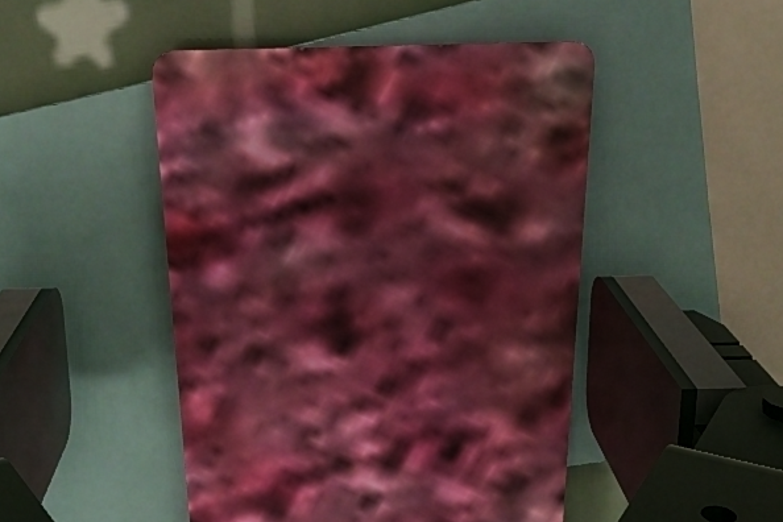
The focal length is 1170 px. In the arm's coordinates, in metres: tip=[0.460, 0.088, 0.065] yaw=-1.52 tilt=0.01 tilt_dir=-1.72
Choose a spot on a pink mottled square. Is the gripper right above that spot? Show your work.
Pink mottled square: at (353, 401)
Where the gripper would land: (325, 322)
Gap right in the picture ≈ 0.003 m
Gap up in the picture ≈ -0.012 m
Picture right, in the arm's axes = (cos(yaw), sin(yaw)) = (cos(-1.52), sin(-1.52)) = (0.051, -0.999)
Picture up, in the arm's axes = (-sin(yaw), cos(yaw)) = (0.999, 0.051)
Move = gap right · picture right + gap up · picture up = 0.003 · (0.051, -0.999) + (-0.012) · (0.999, 0.051) = (-0.012, -0.004) m
Goal = tip + move = (0.460, 0.088) + (-0.012, -0.004) = (0.448, 0.084) m
Length of the move = √((-0.012)² + (-0.004)²) = 0.013 m
Lined up (within 0.02 m)? 0.013 < 0.02, so yes
